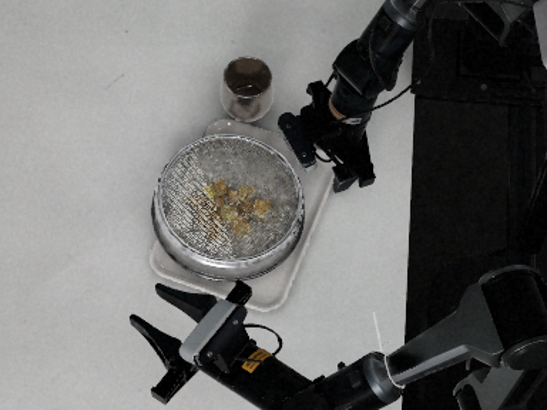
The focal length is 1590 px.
does the camera sit more than 1.1 m from the silver sieve at (x=222, y=271) Yes.
does the camera sit more than 1 m from the point at (x=362, y=9) Yes.
does the camera sit more than 3 m from the point at (x=240, y=154) No.
does the camera sit more than 3 m from the point at (x=110, y=311) No.
does the camera sit more than 5 m from the silver cup at (x=238, y=88) No.
